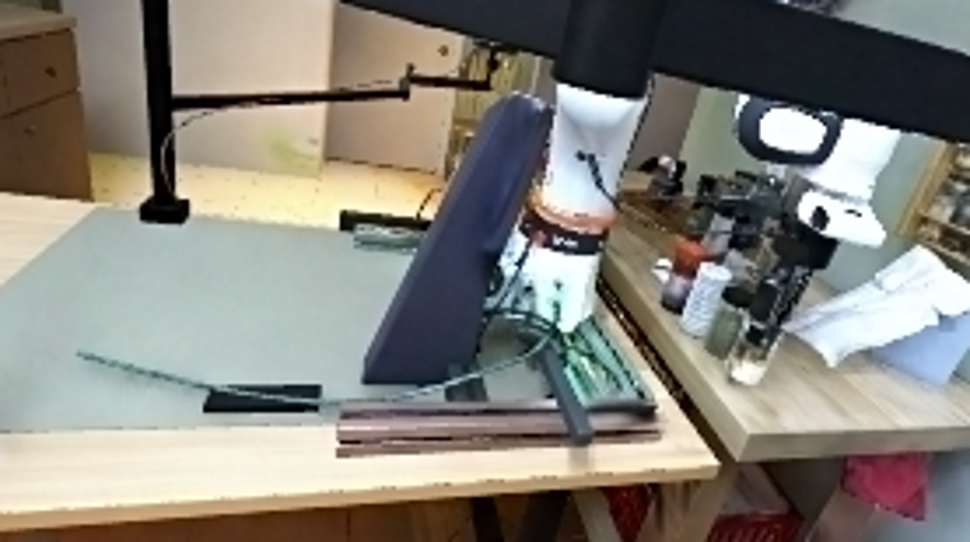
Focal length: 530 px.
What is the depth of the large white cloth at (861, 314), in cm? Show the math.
Actual size ≈ 26.3 cm
Endpoints: (806, 340), (954, 273)
Size in pixels = sqrt((954 - 806)^2 + (340 - 273)^2) = 162 px
Distance = focal length * actual size / size in pixels = 530 * 26.3 / 162 = 86.0 cm
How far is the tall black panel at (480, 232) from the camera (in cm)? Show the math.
Actual size ≈ 37.5 cm
Endpoints: (406, 384), (544, 102)
Size in pixels = sqrt((544 - 406)^2 + (384 - 102)^2) = 314 px
Distance = focal length * actual size / size in pixels = 530 * 37.5 / 314 = 63.3 cm
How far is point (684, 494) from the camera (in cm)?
83.0
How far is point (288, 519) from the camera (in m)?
1.368
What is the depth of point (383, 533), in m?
1.390
